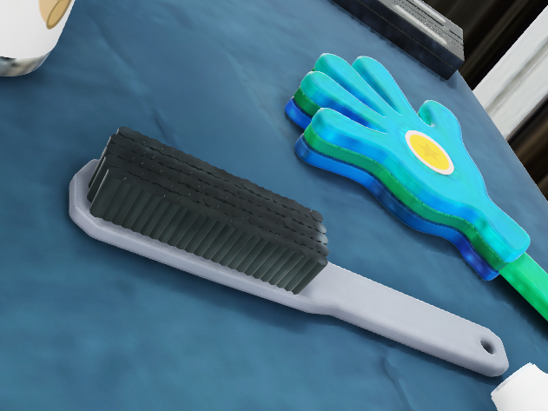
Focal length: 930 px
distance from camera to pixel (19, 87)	37.3 cm
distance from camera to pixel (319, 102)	46.7 cm
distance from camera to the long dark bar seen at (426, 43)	63.6 cm
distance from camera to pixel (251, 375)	32.9 cm
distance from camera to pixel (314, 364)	35.3 cm
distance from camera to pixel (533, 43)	84.1 cm
